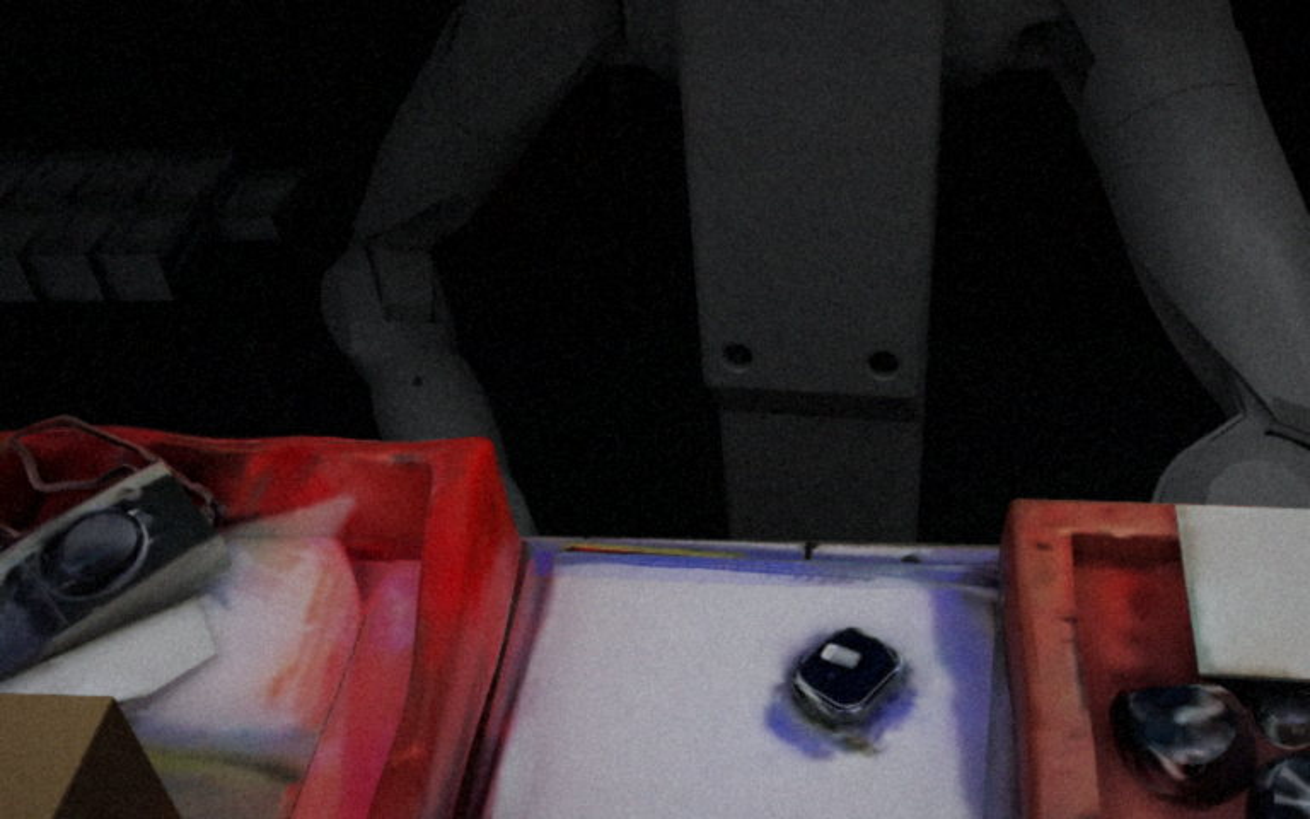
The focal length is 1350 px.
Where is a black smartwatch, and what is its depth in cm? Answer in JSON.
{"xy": [819, 678], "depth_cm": 62.4}
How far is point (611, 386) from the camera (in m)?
3.022
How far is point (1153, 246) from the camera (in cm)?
89.2
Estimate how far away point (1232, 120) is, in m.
0.886
